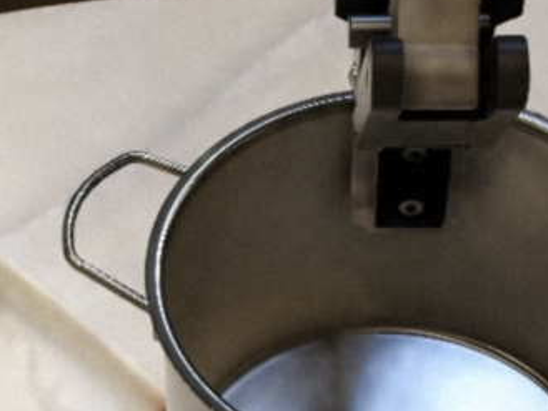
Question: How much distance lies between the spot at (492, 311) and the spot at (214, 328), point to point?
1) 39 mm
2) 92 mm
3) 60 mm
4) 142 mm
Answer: 3

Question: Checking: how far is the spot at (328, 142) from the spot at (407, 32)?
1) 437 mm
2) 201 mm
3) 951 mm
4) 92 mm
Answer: 4

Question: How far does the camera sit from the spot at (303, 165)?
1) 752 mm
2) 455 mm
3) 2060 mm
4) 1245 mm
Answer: 2

